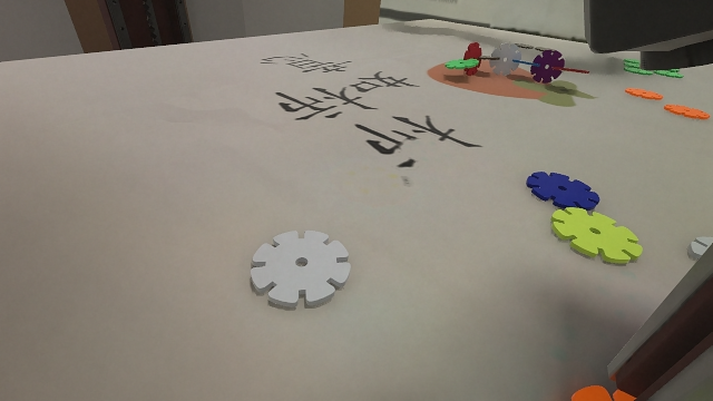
closer to camera (the lime snowflake block at (624, 248) vs the blue snowflake block at (576, 198)) ... the lime snowflake block
closer to camera (the white snowflake block at (314, 248) vs the orange snowflake block at (679, 111)) ... the white snowflake block
closer to camera (the spot at (568, 215) vs the spot at (645, 9)) ... the spot at (645, 9)
closer to camera (the spot at (579, 205) vs the spot at (479, 52)) ... the spot at (579, 205)
closer to camera (the spot at (347, 274) vs the spot at (648, 1)) ... the spot at (648, 1)
Euclidean distance the blue snowflake block at (576, 198) to the orange snowflake block at (679, 111) ... 0.243 meters
the spot at (123, 22) range from camera ... 0.584 meters
distance between the lime snowflake block at (624, 248) and the spot at (479, 52) ... 0.289 meters
